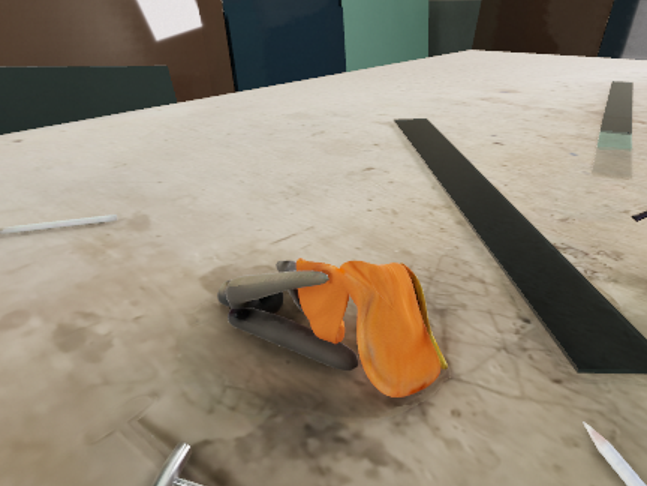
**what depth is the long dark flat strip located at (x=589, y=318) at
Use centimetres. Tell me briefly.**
The depth is 39.1cm.

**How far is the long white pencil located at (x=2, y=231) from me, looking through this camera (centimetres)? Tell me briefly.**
About 50.6cm from the camera.

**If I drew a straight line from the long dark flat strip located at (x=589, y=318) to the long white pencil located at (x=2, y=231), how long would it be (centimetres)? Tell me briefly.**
Roughly 60.3cm.

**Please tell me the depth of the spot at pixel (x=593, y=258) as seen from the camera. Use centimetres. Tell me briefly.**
Roughly 48.6cm.

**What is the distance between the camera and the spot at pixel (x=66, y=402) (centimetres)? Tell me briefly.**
29.8cm.

